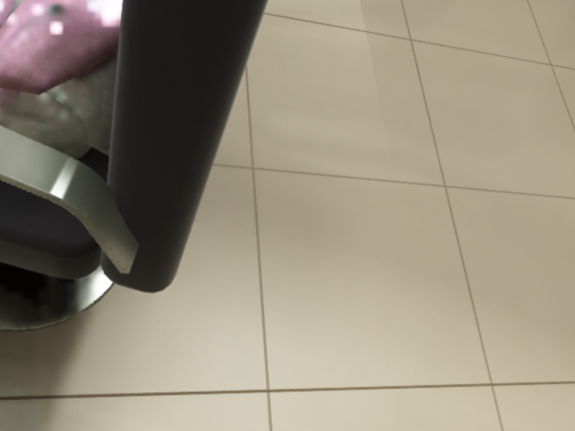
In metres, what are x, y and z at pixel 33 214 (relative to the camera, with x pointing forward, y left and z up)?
(0.707, 0.286, 0.001)

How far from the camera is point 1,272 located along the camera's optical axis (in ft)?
3.782

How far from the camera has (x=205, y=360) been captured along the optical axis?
1.211 meters

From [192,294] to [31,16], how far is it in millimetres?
768

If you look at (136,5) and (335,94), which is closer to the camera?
(136,5)

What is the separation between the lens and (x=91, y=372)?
1139mm

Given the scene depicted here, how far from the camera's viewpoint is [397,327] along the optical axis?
1.372 m

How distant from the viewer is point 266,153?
150.6cm

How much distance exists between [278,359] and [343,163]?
0.547 meters

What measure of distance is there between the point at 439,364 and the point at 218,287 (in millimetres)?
519

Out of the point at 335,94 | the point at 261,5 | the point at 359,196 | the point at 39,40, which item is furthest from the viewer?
the point at 335,94

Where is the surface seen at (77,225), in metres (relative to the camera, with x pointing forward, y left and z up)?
(0.715, 0.240, -0.011)

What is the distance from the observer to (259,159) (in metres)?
1.492

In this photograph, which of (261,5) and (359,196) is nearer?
(261,5)

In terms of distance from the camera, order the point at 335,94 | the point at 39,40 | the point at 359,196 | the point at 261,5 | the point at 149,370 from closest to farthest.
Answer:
the point at 261,5 → the point at 39,40 → the point at 149,370 → the point at 359,196 → the point at 335,94

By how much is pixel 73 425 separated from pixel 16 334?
7.78 inches

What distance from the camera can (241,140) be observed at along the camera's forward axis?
4.933ft

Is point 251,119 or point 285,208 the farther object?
point 251,119

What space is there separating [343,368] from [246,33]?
0.999 meters

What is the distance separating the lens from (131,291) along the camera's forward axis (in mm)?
1238

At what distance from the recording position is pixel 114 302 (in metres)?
1.217

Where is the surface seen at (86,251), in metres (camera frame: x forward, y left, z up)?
(0.713, 0.229, -0.042)

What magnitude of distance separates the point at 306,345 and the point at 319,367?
0.053m
